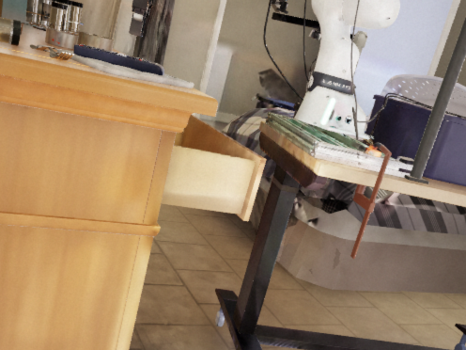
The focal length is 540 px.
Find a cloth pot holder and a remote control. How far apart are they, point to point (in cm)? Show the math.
Cloth pot holder: at (175, 82), depth ≈ 103.0 cm
Remote control: at (88, 53), depth ≈ 102.6 cm
Difference across the image ≈ 17.2 cm
Depth difference = 103.0 - 102.6 = 0.4 cm
Total distance = sqrt(difference across the image^2 + depth difference^2) = sqrt(17.2^2 + 0.4^2) = 17.2 cm
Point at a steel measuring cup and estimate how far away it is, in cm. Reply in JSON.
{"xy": [67, 37], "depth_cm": 122.8}
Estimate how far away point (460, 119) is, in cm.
144.6
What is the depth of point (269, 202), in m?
1.643
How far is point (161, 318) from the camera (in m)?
1.970
